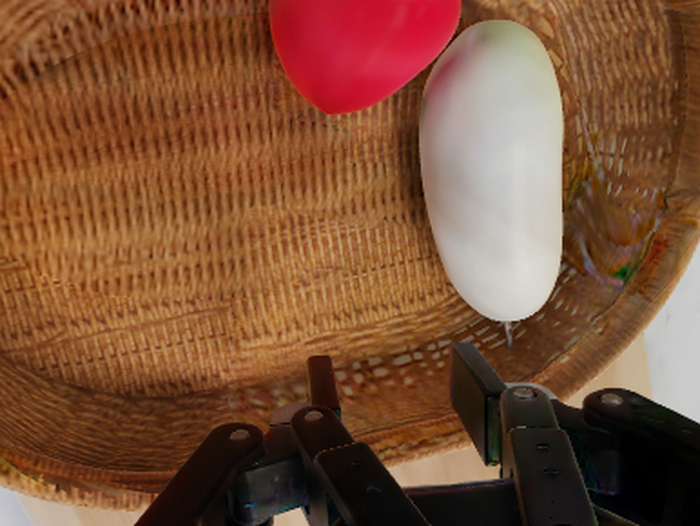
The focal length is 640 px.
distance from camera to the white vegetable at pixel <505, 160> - 27 cm
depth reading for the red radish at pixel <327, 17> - 24 cm
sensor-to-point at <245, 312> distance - 31 cm
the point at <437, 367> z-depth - 34 cm
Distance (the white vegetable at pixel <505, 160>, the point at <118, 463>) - 21 cm
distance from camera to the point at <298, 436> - 15 cm
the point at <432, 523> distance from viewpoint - 12 cm
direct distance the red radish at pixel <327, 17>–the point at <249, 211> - 10 cm
